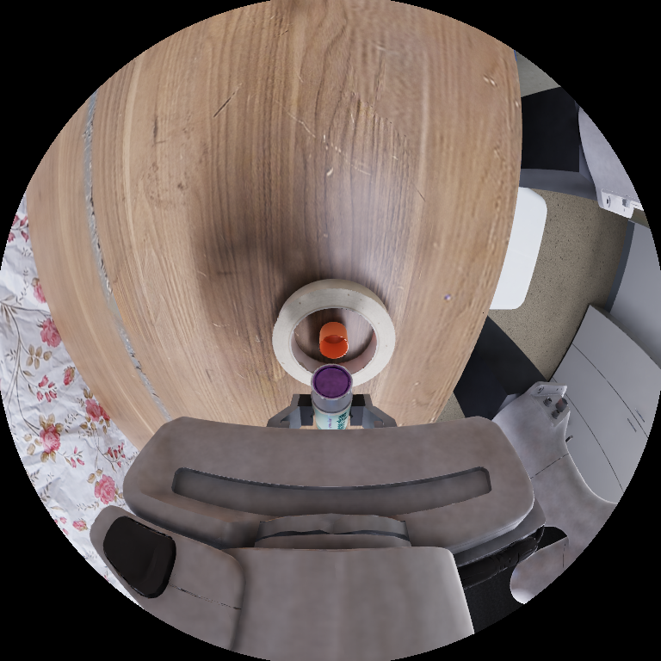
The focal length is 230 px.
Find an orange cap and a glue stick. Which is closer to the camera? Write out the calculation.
Orange cap: at (330, 337), depth ≈ 23.2 cm
Glue stick: at (325, 401), depth ≈ 12.5 cm
Comparison: 12.5 < 23.2
Answer: glue stick
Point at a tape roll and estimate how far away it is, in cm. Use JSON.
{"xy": [382, 322], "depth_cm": 19.8}
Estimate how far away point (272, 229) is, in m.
0.18
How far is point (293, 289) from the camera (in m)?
0.21
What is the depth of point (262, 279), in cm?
20.0
